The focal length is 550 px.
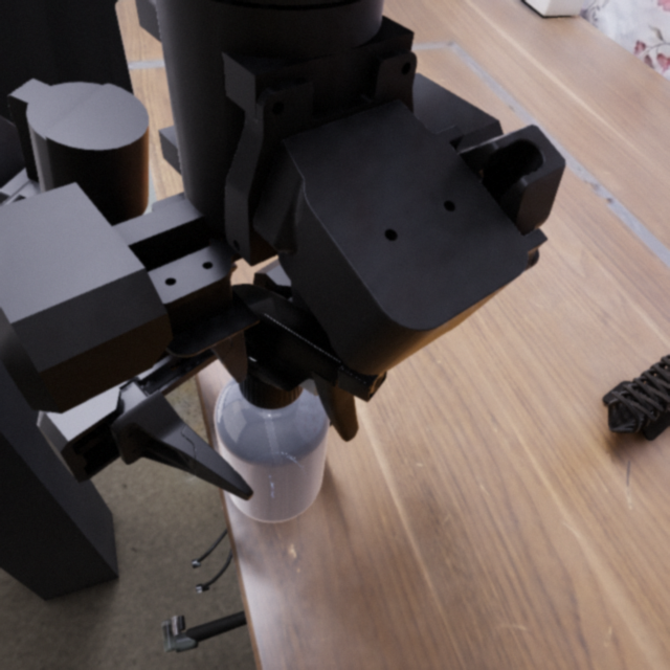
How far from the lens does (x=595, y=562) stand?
1.152ft

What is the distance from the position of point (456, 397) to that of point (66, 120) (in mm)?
313

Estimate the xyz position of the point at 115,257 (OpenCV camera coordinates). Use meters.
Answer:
(-0.057, -0.020, 0.143)

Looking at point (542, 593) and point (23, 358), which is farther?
point (542, 593)

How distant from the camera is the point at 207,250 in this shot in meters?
0.166

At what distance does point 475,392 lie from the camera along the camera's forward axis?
1.400 ft

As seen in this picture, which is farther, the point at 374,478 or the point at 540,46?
the point at 540,46

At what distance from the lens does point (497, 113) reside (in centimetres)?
69.8

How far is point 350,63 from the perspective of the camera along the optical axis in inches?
5.20

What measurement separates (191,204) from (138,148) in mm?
137

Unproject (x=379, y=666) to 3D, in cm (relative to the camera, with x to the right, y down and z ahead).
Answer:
(2.5, 18.5, 30.6)

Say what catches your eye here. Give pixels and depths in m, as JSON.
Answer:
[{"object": "black hair clip", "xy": [648, 412], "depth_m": 0.362}]

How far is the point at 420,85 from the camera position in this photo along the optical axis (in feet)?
0.715

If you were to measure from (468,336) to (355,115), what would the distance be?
1.130 ft

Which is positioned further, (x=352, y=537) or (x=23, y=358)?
(x=352, y=537)

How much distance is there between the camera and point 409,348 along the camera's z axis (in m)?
0.131

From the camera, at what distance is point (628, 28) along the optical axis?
0.856 m

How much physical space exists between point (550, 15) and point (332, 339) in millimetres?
987
